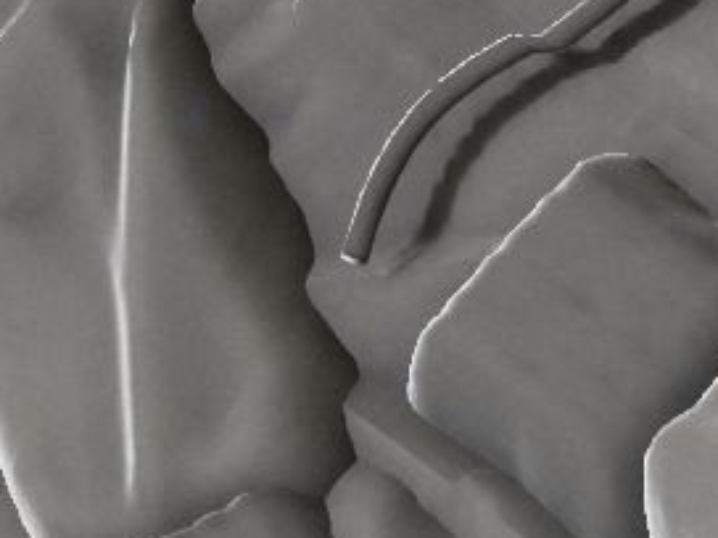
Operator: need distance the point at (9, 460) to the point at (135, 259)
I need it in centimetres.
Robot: 4.5 cm.
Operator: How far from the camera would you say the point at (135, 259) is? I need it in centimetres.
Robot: 103.7 cm.
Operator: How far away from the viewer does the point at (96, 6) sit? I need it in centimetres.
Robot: 107.3 cm.
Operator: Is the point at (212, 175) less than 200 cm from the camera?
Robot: Yep.
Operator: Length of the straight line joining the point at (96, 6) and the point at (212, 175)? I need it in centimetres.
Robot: 4.5 cm.
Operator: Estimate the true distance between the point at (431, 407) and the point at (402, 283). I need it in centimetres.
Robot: 2.7 cm.
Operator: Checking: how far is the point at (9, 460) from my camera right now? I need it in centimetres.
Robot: 104.7 cm.
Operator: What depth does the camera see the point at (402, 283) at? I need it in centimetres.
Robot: 103.5 cm.
